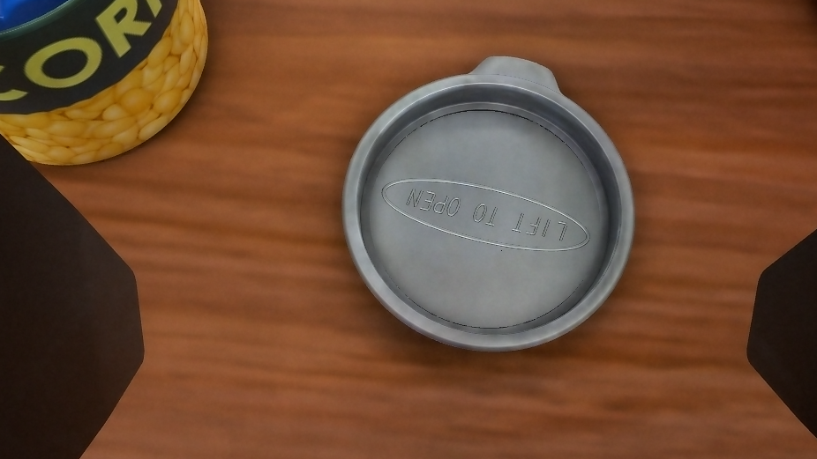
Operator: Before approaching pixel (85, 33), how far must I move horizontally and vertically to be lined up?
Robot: Needs 6.4 cm left and 2.7 cm up to point at pixel (85, 33).
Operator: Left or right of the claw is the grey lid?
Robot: For the grey lid, it's right.
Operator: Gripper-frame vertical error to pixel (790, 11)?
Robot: Just 2.7 cm up.
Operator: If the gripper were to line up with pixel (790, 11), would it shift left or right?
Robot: For pixel (790, 11), it's right.
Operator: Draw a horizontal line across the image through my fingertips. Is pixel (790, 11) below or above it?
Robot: In the image, pixel (790, 11) is above the fingertips.
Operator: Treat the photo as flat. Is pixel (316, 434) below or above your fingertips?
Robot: In the photo, pixel (316, 434) is below the fingertips.
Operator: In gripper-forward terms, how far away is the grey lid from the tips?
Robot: 8.3 cm ahead.
